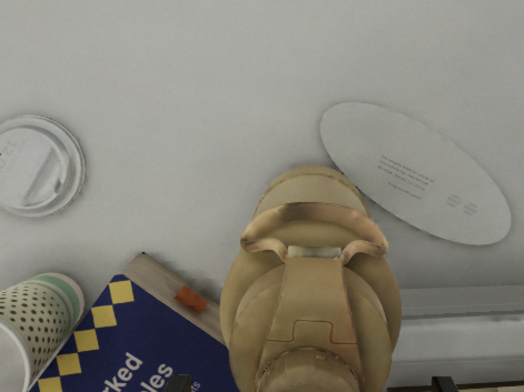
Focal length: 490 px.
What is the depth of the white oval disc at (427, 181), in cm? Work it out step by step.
Real span ~ 19.2 cm
Edges: (324, 113), (506, 234)
Span in the image = sqrt((506 - 324)**2 + (234 - 113)**2) = 219 px
Distance from the camera = focal length * real span / span in the image = 490 * 19.2 / 219 = 43.0 cm
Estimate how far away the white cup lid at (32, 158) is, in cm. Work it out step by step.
Real span ~ 8.9 cm
Edges: (32, 114), (32, 217)
Span in the image = 217 - 114 = 103 px
Distance from the camera = focal length * real span / span in the image = 490 * 8.9 / 103 = 42.3 cm
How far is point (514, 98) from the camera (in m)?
0.426
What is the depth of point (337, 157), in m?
0.425
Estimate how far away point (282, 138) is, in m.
0.429
